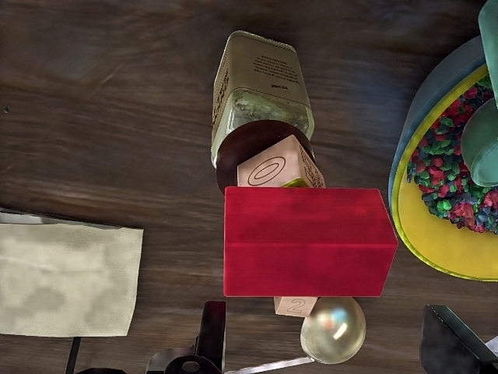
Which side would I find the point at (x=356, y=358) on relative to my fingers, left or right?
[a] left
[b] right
[b]

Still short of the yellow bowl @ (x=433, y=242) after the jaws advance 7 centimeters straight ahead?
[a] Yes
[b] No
[a]

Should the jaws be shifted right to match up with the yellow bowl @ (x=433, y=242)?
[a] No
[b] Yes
[b]

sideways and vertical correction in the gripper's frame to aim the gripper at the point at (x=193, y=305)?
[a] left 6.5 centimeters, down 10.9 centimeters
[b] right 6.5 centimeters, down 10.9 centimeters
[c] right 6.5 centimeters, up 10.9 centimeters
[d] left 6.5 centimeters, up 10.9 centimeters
[a]

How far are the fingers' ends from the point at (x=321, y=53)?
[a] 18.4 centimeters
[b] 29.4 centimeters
[a]

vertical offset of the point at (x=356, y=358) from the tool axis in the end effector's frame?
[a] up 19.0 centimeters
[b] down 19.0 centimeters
[b]

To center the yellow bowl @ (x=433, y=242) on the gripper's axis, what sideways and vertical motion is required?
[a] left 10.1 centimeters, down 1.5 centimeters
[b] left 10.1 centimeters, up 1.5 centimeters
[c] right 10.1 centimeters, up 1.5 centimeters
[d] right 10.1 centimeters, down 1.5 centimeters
[d]

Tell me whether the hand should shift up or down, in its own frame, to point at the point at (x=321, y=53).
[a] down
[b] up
[b]

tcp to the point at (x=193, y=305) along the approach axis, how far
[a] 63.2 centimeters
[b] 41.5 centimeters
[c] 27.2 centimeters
[c]

